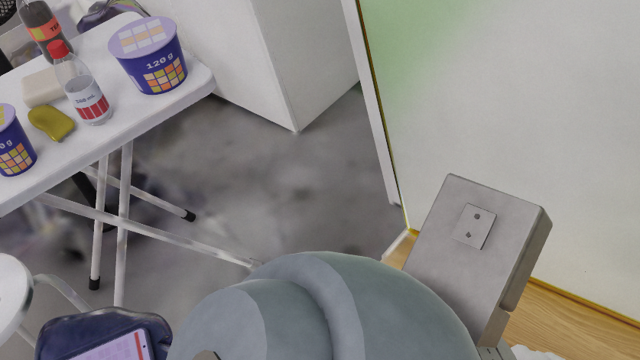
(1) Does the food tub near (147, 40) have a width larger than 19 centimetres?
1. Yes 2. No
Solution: 2.
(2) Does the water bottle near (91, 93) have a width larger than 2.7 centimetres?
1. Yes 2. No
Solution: 1.
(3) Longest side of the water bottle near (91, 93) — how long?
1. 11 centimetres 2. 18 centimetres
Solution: 2.
